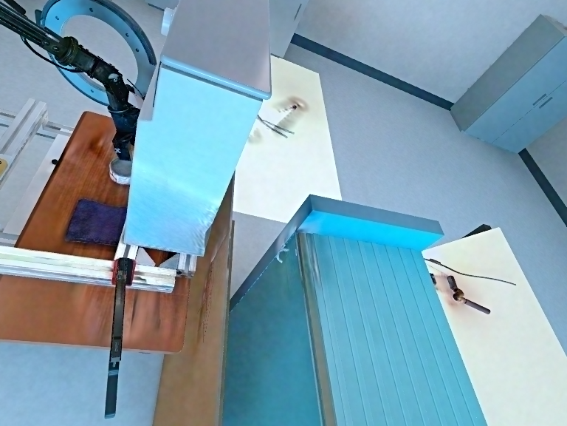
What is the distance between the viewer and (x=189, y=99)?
43.2 centimetres

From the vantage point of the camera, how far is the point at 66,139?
867mm

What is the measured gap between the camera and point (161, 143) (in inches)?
19.24

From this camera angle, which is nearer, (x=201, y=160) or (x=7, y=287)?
(x=201, y=160)

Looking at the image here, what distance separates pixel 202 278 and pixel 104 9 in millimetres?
622

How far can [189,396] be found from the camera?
0.70m

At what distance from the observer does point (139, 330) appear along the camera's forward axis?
0.66 m

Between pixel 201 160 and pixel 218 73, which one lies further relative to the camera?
pixel 201 160

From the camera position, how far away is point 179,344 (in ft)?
2.22

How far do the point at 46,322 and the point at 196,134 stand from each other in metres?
0.45

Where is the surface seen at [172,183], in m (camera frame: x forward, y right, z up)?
(0.560, -0.185, 0.049)

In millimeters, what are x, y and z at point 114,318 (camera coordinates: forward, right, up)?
(590, -296, -184)

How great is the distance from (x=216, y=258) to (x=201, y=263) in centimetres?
20.2

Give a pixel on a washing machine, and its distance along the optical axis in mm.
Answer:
(190, 135), 480 mm

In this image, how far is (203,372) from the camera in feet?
2.06

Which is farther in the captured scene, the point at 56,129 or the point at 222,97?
the point at 56,129

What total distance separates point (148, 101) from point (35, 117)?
0.51 metres

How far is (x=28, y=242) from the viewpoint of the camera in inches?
26.46
